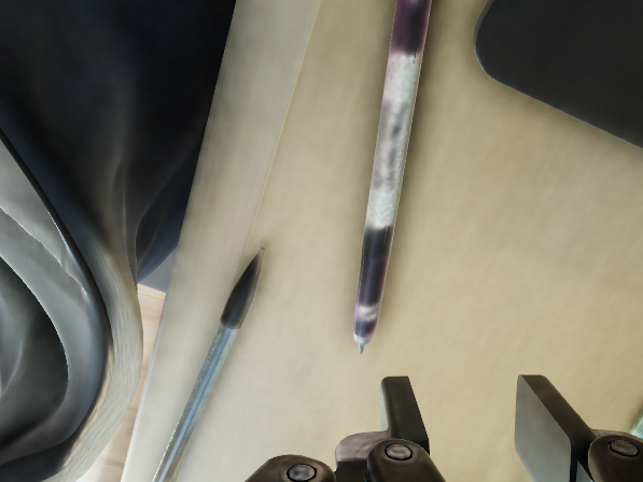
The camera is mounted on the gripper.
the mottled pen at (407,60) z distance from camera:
0.190 metres
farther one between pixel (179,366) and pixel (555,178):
pixel (179,366)
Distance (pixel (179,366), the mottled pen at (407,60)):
0.156 metres
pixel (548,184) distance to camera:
0.219 metres
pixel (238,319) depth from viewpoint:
0.237 metres
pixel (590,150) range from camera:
0.212 metres
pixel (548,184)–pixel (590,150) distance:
0.018 metres
